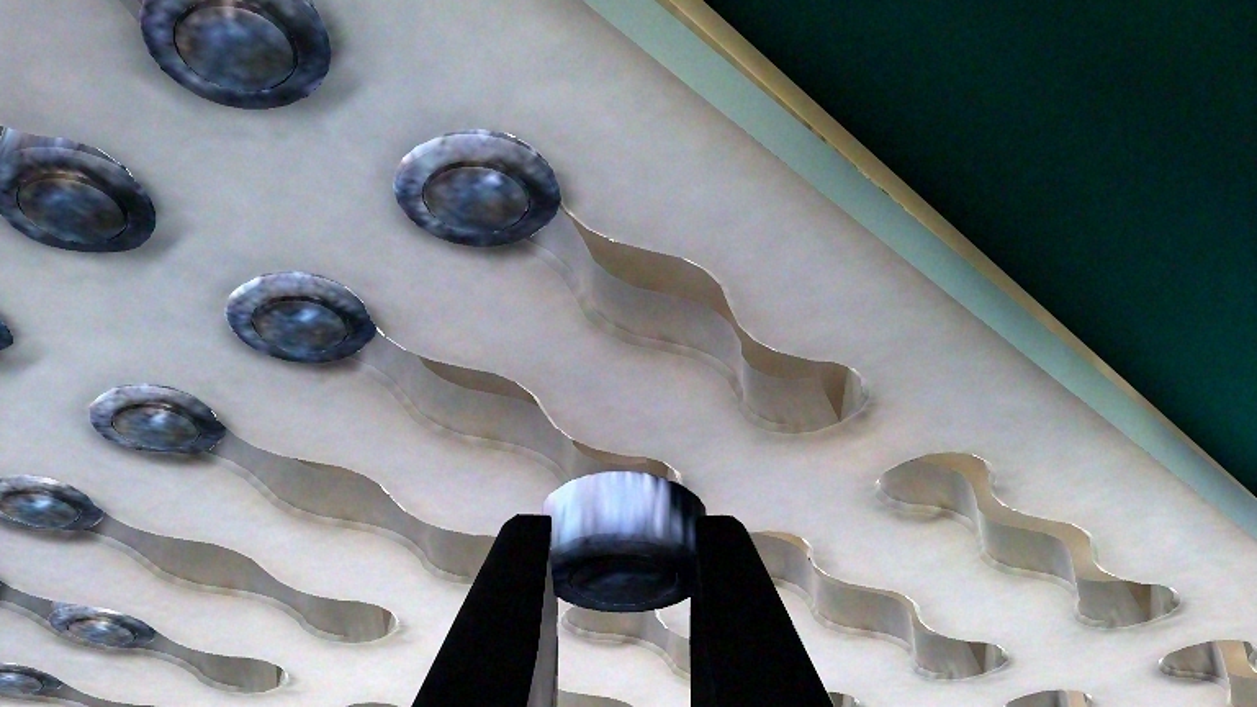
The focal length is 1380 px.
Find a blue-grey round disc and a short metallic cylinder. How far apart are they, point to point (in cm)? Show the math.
Blue-grey round disc: pixel (475, 192), depth: about 10.0 cm
Short metallic cylinder: pixel (606, 519), depth: about 9.5 cm
Gap in the image plane: about 2.5 cm
Depth gap = 10.0 - 9.5 = 0.5 cm
Distance = sqrt(gap in the image plane^2 + depth gap^2) = sqrt(2.5^2 + 0.5^2) = 2.5 cm
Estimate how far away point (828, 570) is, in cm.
15.0
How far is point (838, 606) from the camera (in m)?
0.164
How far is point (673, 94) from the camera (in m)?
0.093
